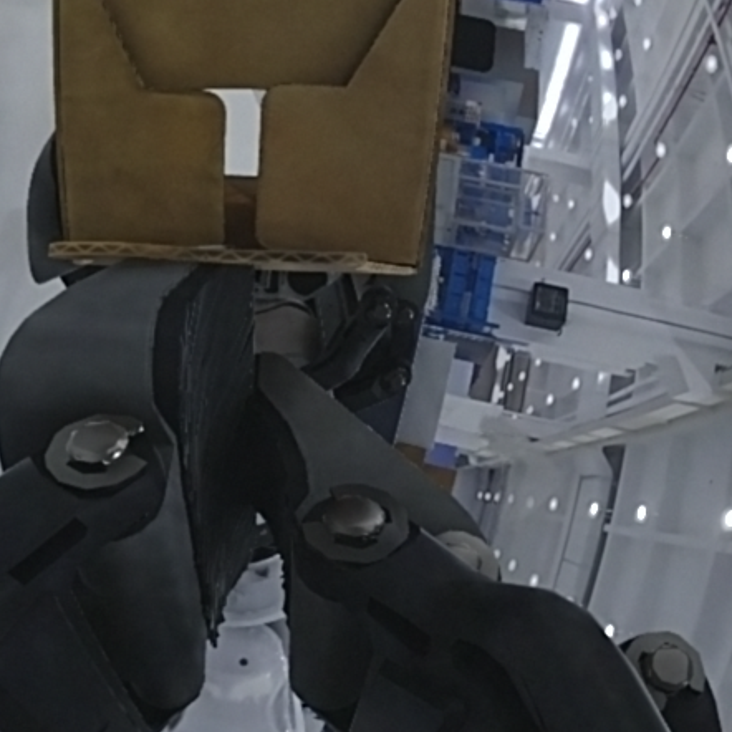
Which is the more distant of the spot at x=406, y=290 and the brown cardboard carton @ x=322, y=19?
The spot at x=406, y=290 is further.
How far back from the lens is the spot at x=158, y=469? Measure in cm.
Somewhere near 3.9 centimetres.
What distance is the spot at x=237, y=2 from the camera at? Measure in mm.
Roughly 84 millimetres.
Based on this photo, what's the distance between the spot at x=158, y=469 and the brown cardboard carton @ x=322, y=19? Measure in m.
They're about 0.091 metres apart.
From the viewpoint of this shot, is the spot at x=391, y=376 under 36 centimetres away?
Yes
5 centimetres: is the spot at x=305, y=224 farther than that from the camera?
Yes
